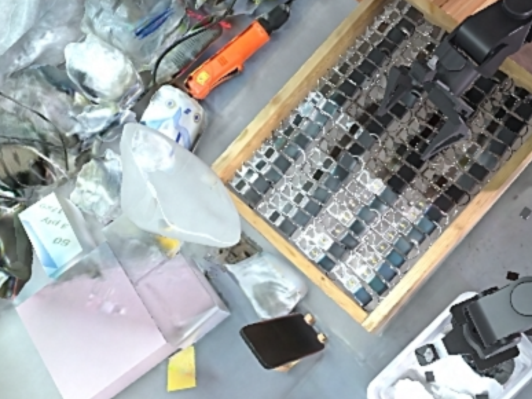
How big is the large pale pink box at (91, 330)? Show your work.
Real span ≈ 22.9 cm
Opposite edges: (56, 277), (128, 385)
Span in pixels = sqrt((128 - 56)^2 + (385 - 277)^2) = 130 px
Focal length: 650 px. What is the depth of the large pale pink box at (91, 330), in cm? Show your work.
Distance = focal length * real span / span in pixels = 650 * 22.9 / 130 = 114.5 cm
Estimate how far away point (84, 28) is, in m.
1.200
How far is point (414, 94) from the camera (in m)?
1.086
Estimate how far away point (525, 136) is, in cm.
104.1
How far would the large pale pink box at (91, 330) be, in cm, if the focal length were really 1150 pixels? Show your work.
Distance = focal length * real span / span in pixels = 1150 * 22.9 / 130 = 202.6 cm
